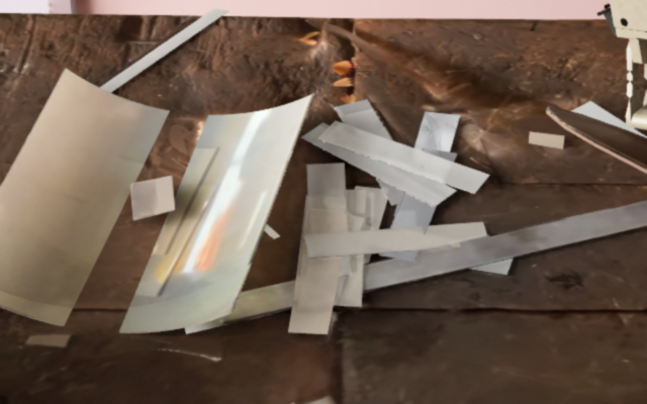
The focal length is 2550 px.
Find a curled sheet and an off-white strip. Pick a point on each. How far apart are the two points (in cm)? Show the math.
Curled sheet: pixel (48, 208), depth: about 162.6 cm
Off-white strip: pixel (308, 282), depth: about 157.2 cm
Difference across the image: about 17.3 cm
Depth difference = 162.6 - 157.2 = 5.4 cm
Total distance = sqrt(difference across the image^2 + depth difference^2) = sqrt(17.3^2 + 5.4^2) = 18.1 cm
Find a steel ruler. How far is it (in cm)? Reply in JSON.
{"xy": [616, 224], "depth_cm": 161.7}
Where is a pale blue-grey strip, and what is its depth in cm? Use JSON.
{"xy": [403, 217], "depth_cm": 162.5}
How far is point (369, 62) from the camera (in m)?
1.769
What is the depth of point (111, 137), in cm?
169.4
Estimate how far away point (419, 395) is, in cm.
149.7
